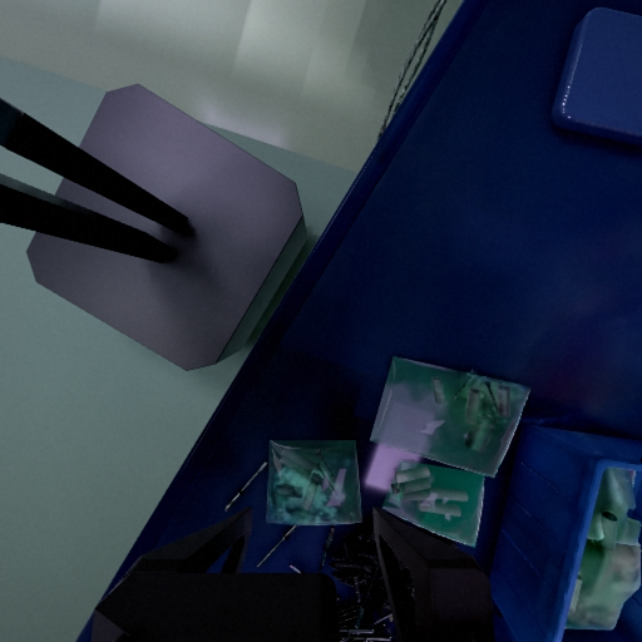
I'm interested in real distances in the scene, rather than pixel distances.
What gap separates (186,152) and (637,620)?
98.3 centimetres

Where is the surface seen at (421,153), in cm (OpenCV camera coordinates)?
(6.6, -10.9, 15.3)

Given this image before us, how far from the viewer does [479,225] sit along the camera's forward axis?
0.156 metres

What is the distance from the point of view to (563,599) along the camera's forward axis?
0.125 meters

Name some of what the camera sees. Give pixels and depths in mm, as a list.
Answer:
- green bag (331, 494): 158 mm

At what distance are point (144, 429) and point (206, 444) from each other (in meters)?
1.054

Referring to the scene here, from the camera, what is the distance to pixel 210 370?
920 millimetres

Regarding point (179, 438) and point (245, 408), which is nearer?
point (245, 408)

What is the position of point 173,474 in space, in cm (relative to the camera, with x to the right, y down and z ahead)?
(-60.1, 62.7, 95.3)

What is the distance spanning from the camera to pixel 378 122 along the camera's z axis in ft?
2.786

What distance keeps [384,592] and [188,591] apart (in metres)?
0.158

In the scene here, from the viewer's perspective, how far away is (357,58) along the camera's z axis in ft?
2.737

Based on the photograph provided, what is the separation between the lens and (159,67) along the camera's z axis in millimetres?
841

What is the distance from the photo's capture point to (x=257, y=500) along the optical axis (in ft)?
0.561

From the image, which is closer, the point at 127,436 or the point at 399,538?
the point at 399,538

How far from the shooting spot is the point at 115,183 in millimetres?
423

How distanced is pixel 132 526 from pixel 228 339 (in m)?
1.007

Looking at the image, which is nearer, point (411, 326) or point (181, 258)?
point (411, 326)
